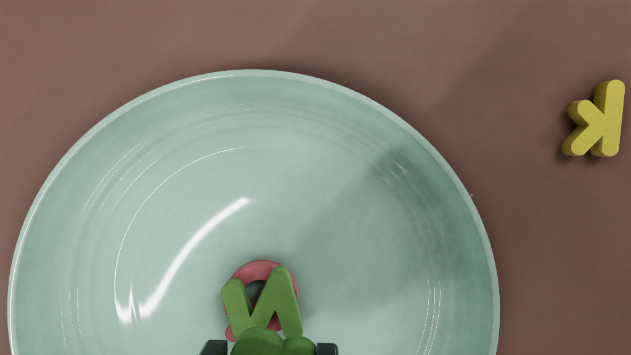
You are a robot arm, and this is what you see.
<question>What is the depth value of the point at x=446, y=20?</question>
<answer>19.3 cm</answer>
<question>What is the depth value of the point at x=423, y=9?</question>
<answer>19.2 cm</answer>
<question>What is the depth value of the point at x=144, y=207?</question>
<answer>19.4 cm</answer>
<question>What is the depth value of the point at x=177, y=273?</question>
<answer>19.5 cm</answer>
